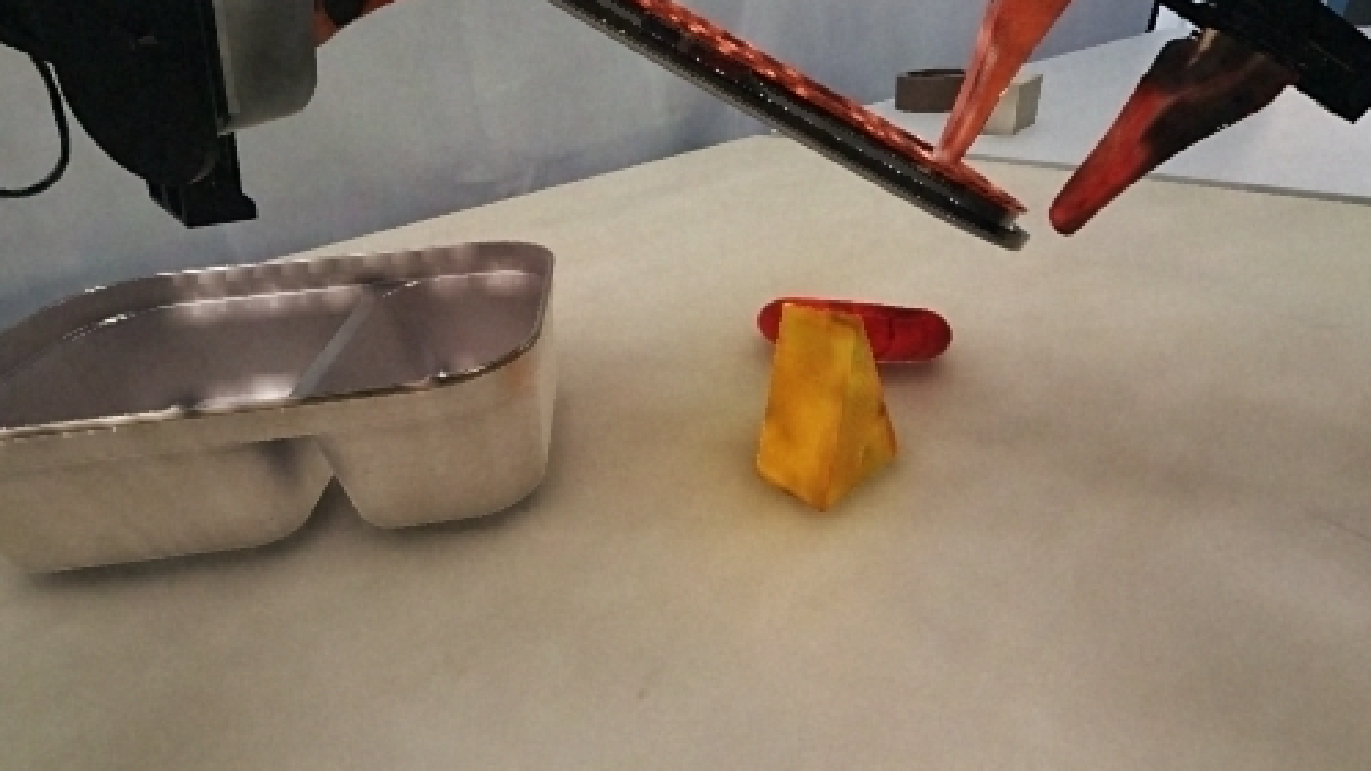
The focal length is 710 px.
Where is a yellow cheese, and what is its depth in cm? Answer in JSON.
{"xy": [827, 395], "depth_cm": 24.5}
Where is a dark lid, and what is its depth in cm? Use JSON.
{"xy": [662, 37], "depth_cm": 20.5}
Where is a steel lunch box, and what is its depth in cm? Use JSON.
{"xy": [243, 422], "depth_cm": 21.8}
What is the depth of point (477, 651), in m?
0.21
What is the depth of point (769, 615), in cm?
21.7
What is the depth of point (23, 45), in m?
0.12
